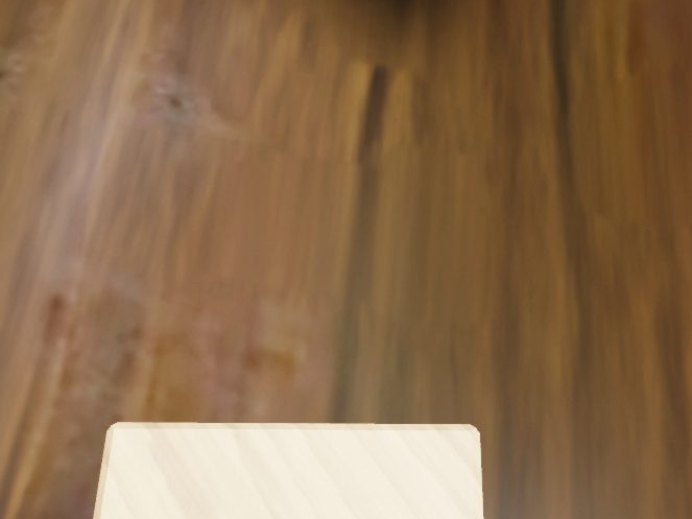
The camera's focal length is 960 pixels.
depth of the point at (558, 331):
34.5 cm
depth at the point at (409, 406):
32.7 cm
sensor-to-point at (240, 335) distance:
33.0 cm
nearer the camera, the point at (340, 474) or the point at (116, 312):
The point at (340, 474)
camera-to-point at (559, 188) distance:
37.1 cm
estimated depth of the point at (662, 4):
41.9 cm
